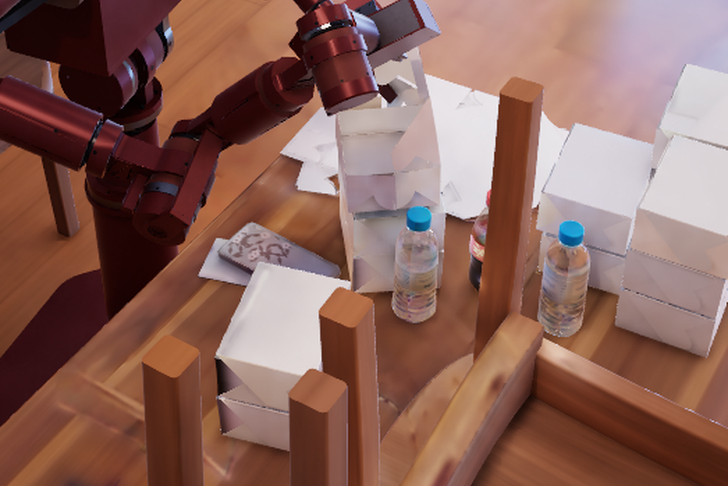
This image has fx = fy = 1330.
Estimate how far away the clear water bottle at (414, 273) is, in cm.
171.9
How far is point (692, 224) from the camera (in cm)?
160.2
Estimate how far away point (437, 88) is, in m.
2.172
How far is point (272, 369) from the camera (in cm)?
152.1
